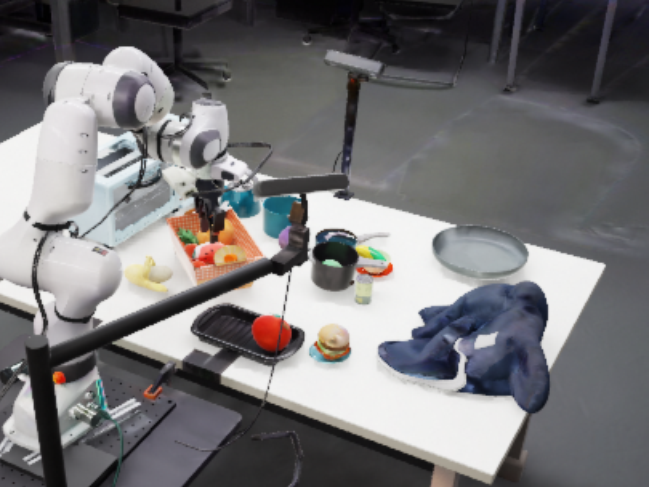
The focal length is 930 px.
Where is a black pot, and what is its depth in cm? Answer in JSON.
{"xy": [318, 253], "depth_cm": 233.1}
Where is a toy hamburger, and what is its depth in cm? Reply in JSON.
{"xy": [329, 345], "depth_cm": 204.3}
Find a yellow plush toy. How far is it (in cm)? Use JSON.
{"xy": [140, 277], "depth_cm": 228.1}
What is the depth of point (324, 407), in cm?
193.8
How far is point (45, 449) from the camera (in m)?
1.49
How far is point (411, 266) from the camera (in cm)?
241.0
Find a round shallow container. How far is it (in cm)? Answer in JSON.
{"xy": [502, 257], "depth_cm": 244.5}
